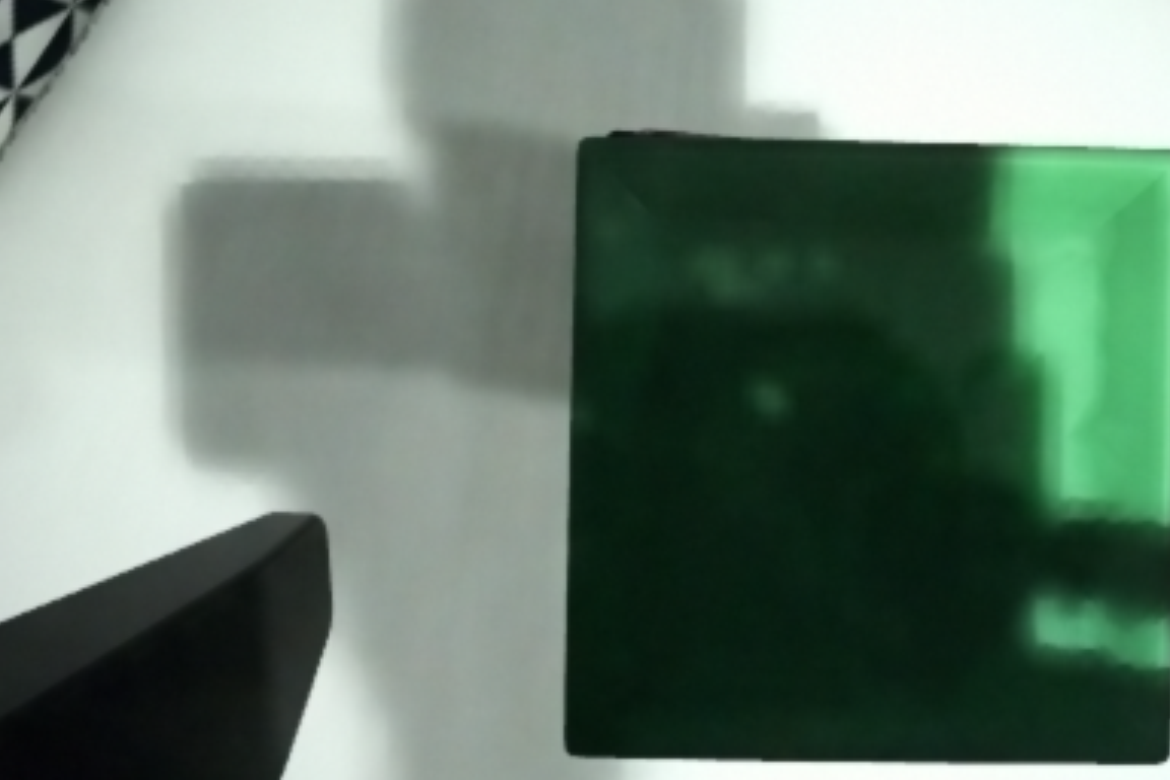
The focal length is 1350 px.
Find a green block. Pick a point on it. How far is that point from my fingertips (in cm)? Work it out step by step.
Where the fingertips would meet: at (863, 595), depth ≈ 10.9 cm
Green block: at (866, 397), depth ≈ 11.7 cm
Forward = object depth - fingertip depth = 11.7 - 10.9 = 0.8 cm
Right of the fingertips ≈ 0.1 cm
Down from the fingertips ≈ -1.6 cm
Total distance = sqrt(forward^2 + right^2 + down^2) = sqrt(0.8^2 + 0.1^2 + (-1.6)^2) = 1.8 cm
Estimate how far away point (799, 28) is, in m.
0.330
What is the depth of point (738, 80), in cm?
33.0
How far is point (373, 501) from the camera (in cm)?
33.2
